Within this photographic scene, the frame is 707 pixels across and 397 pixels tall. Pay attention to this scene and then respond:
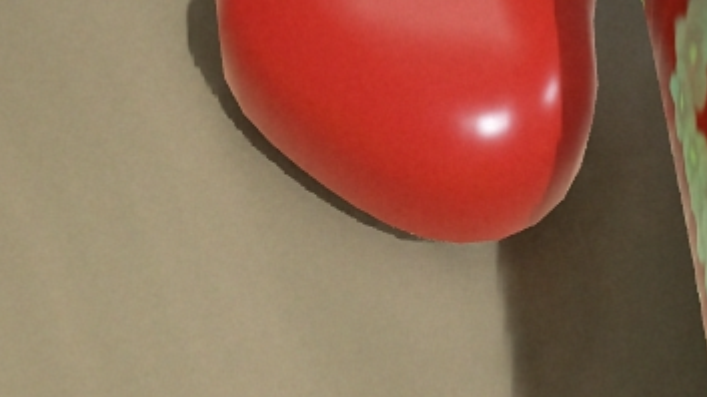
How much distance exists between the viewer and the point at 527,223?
20.3 centimetres

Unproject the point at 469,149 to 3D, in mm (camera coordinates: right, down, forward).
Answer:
(13, -5, 190)

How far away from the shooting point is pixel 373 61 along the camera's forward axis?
19.2 centimetres

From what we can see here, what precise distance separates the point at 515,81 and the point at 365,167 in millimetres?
20

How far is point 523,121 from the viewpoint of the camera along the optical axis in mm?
191

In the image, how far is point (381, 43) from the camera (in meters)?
0.193

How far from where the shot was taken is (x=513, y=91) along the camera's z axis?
0.626 ft

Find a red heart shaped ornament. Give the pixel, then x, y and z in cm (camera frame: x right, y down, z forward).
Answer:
[363,57], at (0.1, -1.6, 19.2)

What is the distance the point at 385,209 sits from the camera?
0.660ft

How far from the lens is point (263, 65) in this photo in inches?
7.79

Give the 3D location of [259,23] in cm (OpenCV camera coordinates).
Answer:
(-1.1, -2.0, 19.7)

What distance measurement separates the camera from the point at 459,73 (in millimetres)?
191
